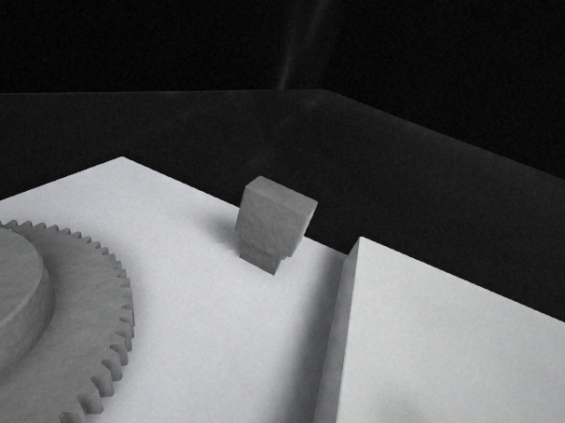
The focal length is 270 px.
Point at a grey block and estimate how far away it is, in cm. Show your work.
Location: (276, 223)
Edge pixels: (238, 212), (300, 240)
Size in pixels = sqrt((300 - 238)**2 + (240 - 212)**2) = 68 px
Physical size ~ 2.1 cm
Distance = focal length * physical size / size in pixels = 270 * 2.1 / 68 = 8.3 cm
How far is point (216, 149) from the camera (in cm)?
17.8
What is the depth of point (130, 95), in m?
0.218
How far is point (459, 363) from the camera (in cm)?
6.5
